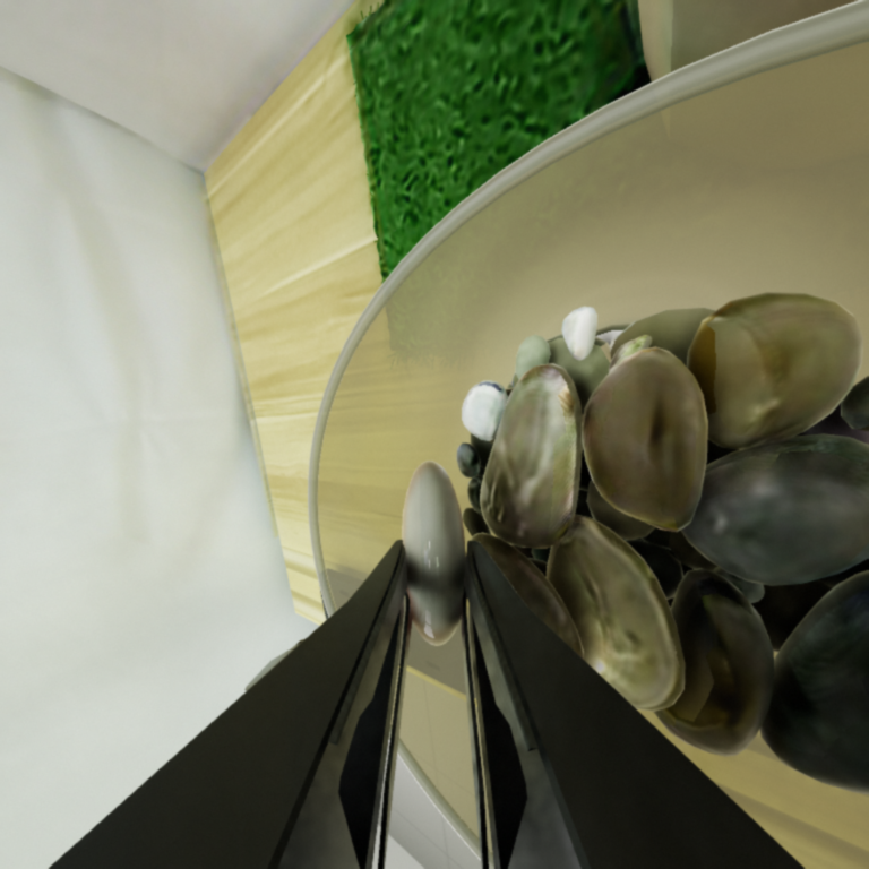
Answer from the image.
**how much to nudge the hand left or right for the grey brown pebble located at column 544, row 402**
1.5 inches right

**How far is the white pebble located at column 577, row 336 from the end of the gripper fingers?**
About 3.6 inches

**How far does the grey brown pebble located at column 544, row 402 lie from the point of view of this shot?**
About 3.9 inches

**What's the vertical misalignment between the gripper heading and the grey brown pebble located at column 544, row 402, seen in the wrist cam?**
1.8 inches up

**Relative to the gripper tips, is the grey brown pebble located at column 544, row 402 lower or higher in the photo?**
Higher

